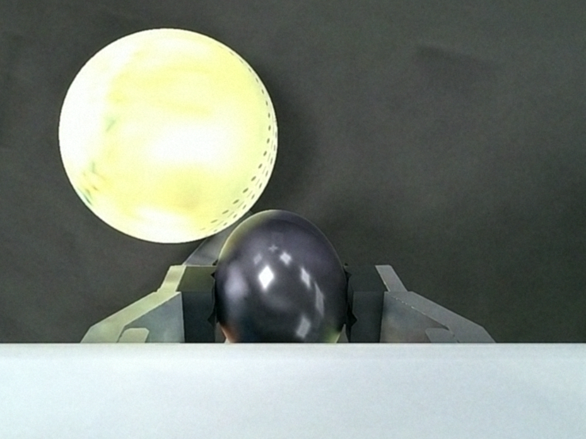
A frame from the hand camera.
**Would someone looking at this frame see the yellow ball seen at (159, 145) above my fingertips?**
Yes.

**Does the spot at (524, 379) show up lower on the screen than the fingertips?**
Yes.

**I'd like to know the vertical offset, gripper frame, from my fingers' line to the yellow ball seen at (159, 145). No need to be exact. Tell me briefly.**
Estimate: 4 cm up.

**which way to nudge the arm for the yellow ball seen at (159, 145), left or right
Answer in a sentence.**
The answer is left.

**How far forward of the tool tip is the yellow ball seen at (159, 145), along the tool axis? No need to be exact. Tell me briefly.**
Roughly 2 cm ahead of the tips.

